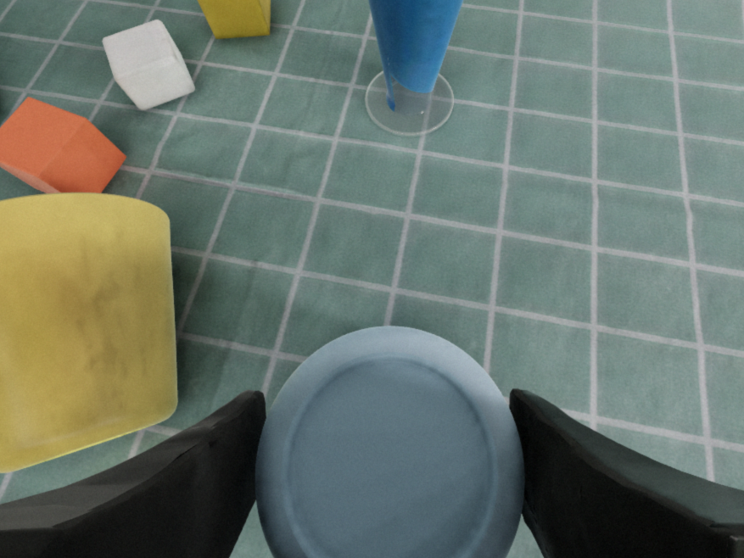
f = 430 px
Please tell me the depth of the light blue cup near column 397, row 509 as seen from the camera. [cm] The depth is 8.5 centimeters.
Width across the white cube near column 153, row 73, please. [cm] Looks like 4.0 centimeters.
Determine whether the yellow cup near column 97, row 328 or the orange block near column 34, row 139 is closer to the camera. Going with the yellow cup.
